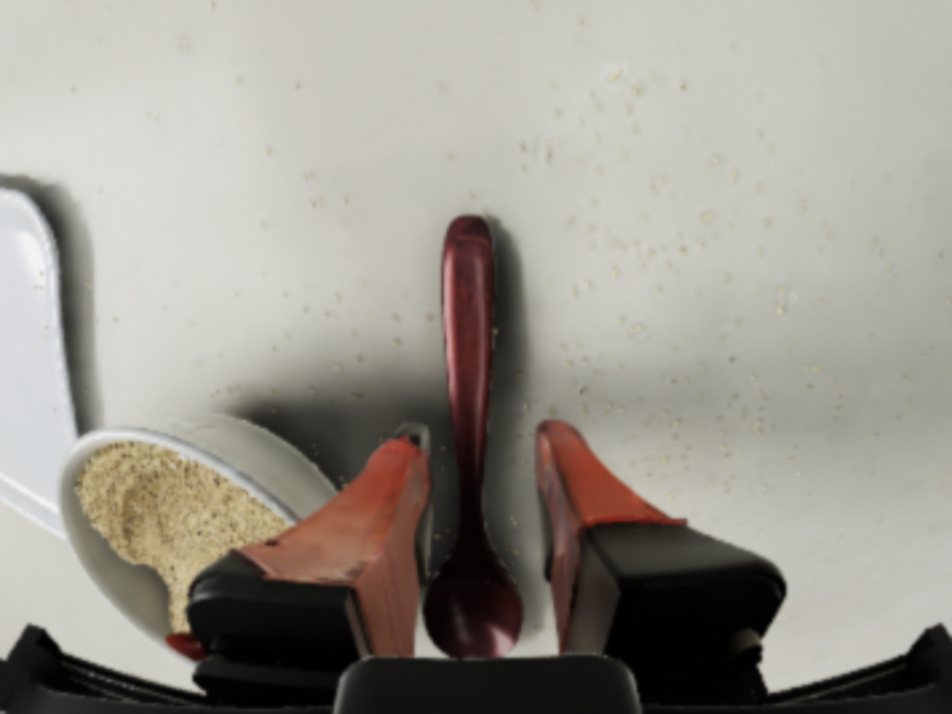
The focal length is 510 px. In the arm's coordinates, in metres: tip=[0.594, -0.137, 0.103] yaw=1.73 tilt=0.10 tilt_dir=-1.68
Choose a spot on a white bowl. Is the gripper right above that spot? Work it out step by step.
White bowl: pixel (263, 458)
Going straight down, the gripper lands at: (495, 387)
Error right in the image ~ -0.064 m
Error up in the image ~ -0.008 m
Image right, in the arm's axes = (cos(yaw), sin(yaw)) = (cos(1.73), sin(1.73)) = (-0.159, 0.987)
Image up, in the arm's axes = (-sin(yaw), cos(yaw)) = (-0.987, -0.159)
Move = error right * image right + error up * image up = -0.064 * (-0.159, 0.987) + (-0.008) * (-0.987, -0.159) = (0.018, -0.062) m
Target = tip + move = (0.594, -0.137) + (0.018, -0.062) = (0.612, -0.199) m
Distance to move = sqrt(0.018**2 + (-0.062)**2) = 0.065 m
Lined up (within 0.02 m)? 0.065 >= 0.02, so no
